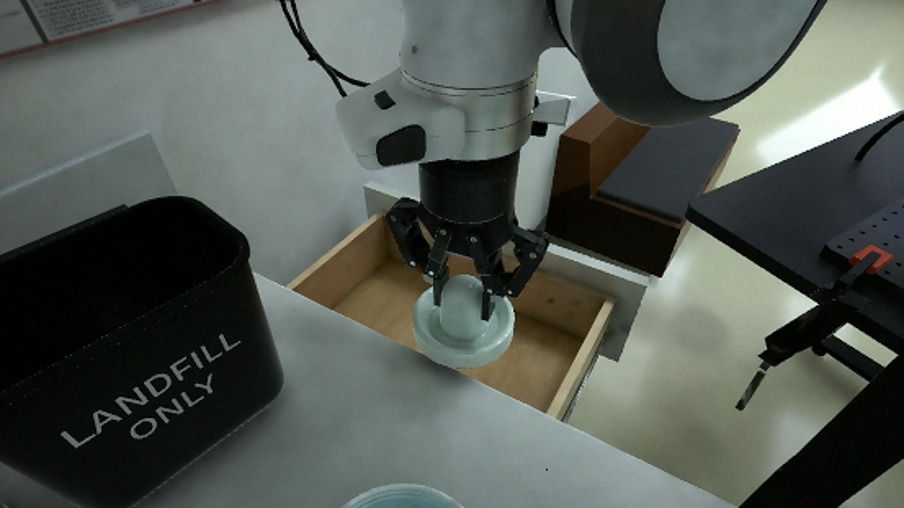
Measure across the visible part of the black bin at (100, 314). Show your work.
True span ≈ 19.6 cm
Opposite edges: (53, 233), (158, 487)
Span in the image = √((158 - 53)² + (487 - 233)²) = 275 px
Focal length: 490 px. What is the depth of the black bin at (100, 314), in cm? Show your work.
Depth = focal length × true span / span in the image = 490 × 19.6 / 275 = 34.9 cm
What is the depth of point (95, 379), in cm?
28.3
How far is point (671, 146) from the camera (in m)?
1.974
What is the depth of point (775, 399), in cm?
146.9
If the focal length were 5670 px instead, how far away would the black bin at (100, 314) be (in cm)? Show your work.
Depth = focal length × true span / span in the image = 5670 × 19.6 / 275 = 404.1 cm
